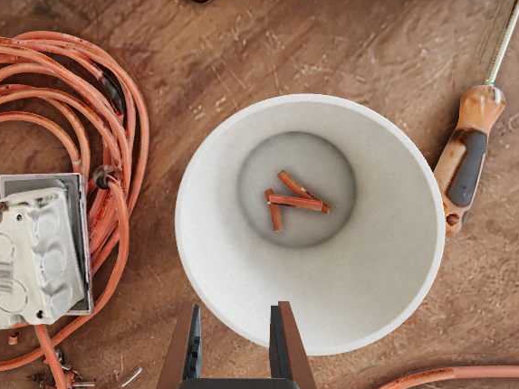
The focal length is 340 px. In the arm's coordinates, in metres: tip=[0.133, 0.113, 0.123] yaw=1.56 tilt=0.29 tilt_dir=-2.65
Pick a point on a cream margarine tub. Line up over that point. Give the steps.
Cream margarine tub: at (377, 185)
Where the gripper would land: (261, 223)
Gap right in the picture ≈ 0.083 m
Gap up in the picture ≈ 0.042 m
Picture right, in the arm's axes = (cos(yaw), sin(yaw)) = (cos(1.56), sin(1.56)) = (0.011, 1.000)
Picture up, in the arm's axes = (-sin(yaw), cos(yaw)) = (-1.000, 0.011)
Move = gap right * picture right + gap up * picture up = 0.083 * (0.011, 1.000) + 0.042 * (-1.000, 0.011) = (-0.041, 0.083) m
Goal = tip + move = (0.133, 0.113) + (-0.041, 0.083) = (0.092, 0.196) m
Length of the move = sqrt((-0.041)^2 + 0.083^2) = 0.093 m
Lined up before the move (within 0.02 m)? 0.093 >= 0.02, so no
